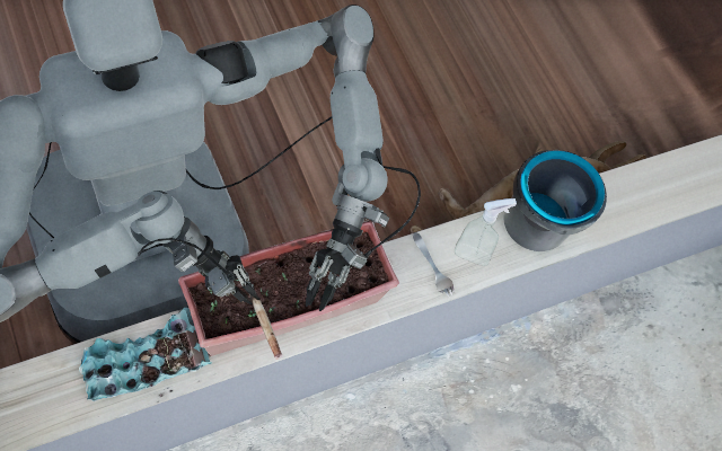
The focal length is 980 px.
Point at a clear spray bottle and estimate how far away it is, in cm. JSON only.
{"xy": [480, 236], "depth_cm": 246.3}
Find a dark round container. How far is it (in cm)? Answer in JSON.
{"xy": [543, 194], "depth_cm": 268.3}
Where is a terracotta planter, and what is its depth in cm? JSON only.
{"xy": [369, 295], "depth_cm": 233.7}
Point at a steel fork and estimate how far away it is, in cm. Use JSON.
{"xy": [442, 282], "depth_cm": 253.3}
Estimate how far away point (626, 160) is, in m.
3.384
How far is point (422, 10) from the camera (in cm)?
363.9
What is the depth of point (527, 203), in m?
2.464
